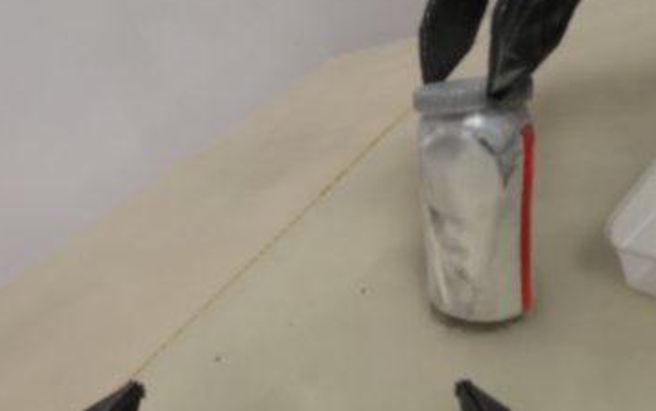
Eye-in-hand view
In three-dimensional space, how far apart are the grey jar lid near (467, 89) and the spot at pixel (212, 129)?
686 mm
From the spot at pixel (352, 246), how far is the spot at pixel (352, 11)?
887 mm
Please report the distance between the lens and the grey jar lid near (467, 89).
172 mm
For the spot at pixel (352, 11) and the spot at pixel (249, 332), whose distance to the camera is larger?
the spot at pixel (352, 11)
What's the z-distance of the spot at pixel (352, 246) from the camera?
326 mm
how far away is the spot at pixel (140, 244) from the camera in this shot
491 mm
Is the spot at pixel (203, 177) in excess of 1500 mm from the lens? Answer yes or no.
no
